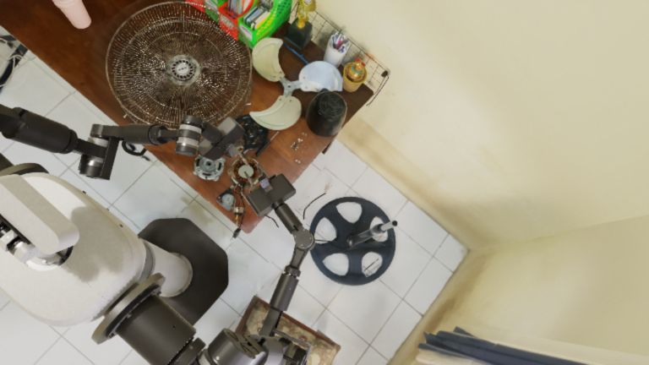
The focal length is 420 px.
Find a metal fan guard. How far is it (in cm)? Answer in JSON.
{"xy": [198, 71], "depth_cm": 151.0}
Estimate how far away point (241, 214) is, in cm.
146.0
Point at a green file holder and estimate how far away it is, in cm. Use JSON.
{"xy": [275, 17], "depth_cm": 159.6}
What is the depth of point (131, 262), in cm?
81.1
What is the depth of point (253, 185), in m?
1.352
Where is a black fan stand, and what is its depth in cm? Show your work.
Position in the image: (351, 242)
Edges: (348, 286), (356, 196)
Size in the image = sqrt((356 - 348)**2 + (286 - 196)**2) = 90 px
True size ~ 48.5 cm
Depth = focal length * true size / size in the image = 420 * 48.5 / 90 = 226.3 cm
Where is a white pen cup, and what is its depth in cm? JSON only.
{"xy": [331, 52], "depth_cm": 159.1}
